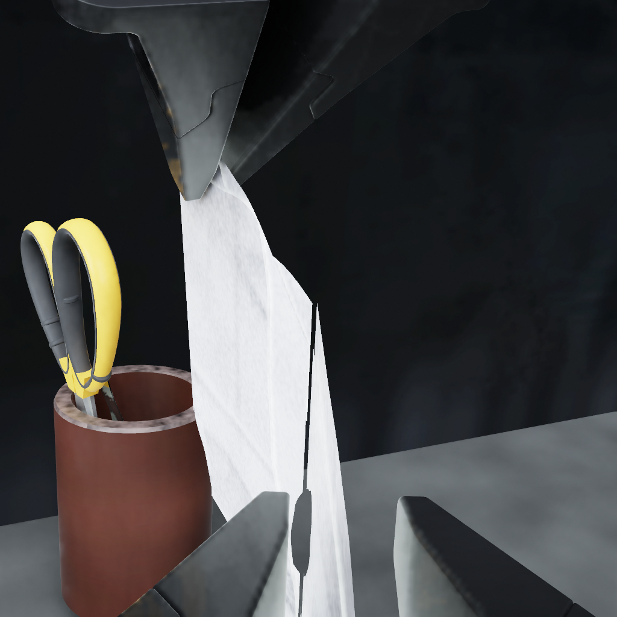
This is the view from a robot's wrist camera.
<question>Which one's further back, the point at x=586, y=582 or the yellow handled scissors at x=70, y=349?</question>
<answer>The point at x=586, y=582</answer>
<question>Which one's further back, the point at x=65, y=287 or the point at x=314, y=573?</question>
<answer>The point at x=65, y=287</answer>
<question>Which one's further back, the point at x=179, y=581 or the point at x=199, y=406?</question>
<answer>The point at x=199, y=406</answer>
<question>Which one's further back, the point at x=37, y=278 or the point at x=453, y=484?</question>
<answer>The point at x=453, y=484</answer>
<question>What's the 3D distance the point at x=37, y=278 to the yellow handled scissors at x=70, y=349, in centimetres? Round it.</question>
<answer>4cm</answer>
